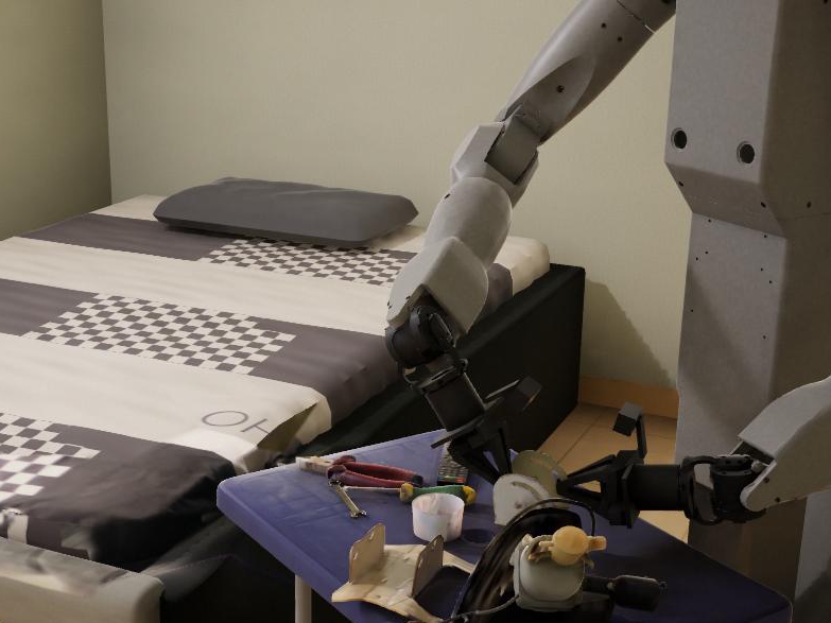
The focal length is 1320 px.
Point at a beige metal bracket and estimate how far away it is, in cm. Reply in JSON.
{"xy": [386, 584], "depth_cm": 154.7}
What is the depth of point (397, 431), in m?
2.71
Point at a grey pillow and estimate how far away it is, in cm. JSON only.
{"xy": [358, 232], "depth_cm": 359.4}
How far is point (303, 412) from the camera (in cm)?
254.0
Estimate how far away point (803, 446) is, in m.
1.53
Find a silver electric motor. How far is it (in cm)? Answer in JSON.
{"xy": [544, 556], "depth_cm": 144.3}
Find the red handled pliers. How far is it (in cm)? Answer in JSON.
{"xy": [339, 467], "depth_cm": 186.3}
